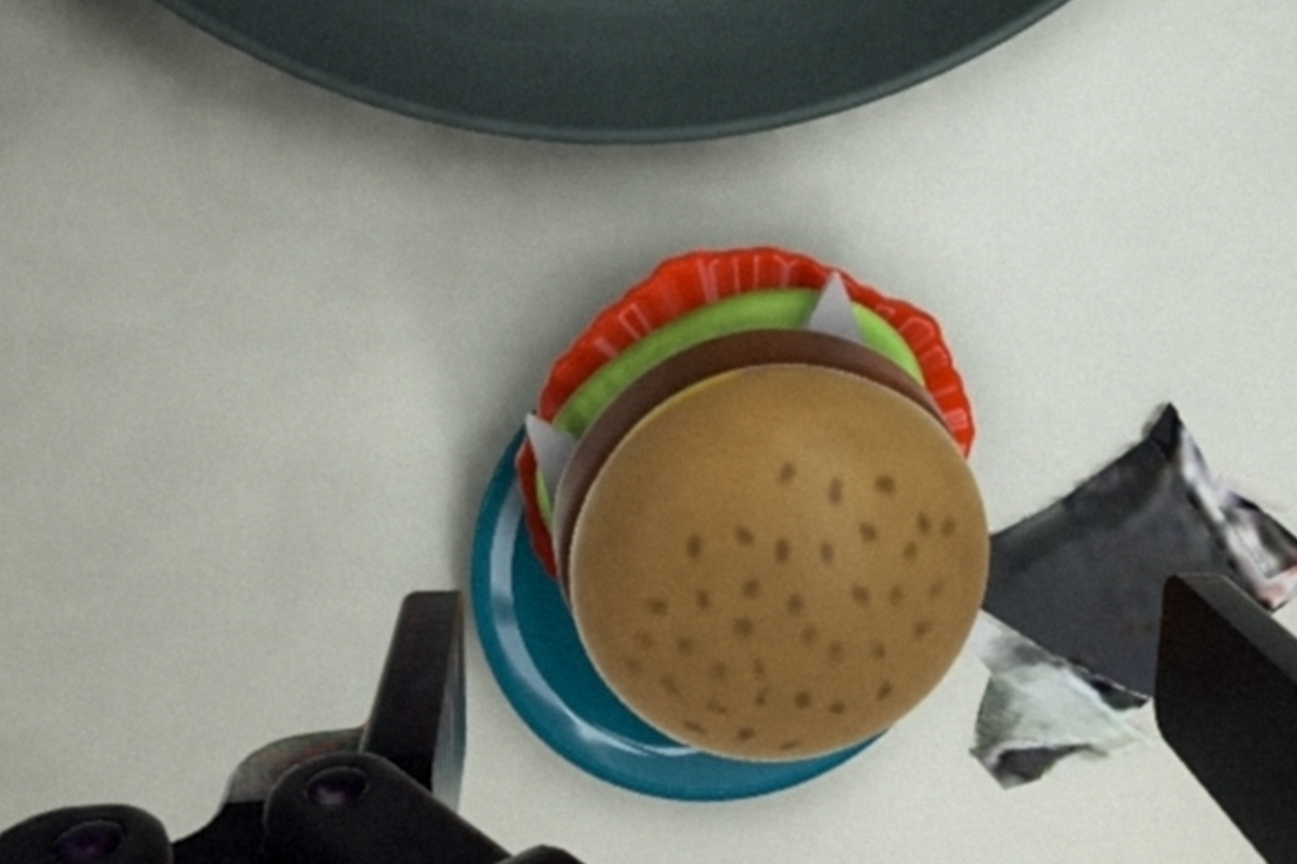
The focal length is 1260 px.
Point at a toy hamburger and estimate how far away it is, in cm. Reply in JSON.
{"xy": [722, 467], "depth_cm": 17.4}
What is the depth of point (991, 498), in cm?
25.7
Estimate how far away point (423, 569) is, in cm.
25.2
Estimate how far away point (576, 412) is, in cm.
20.9
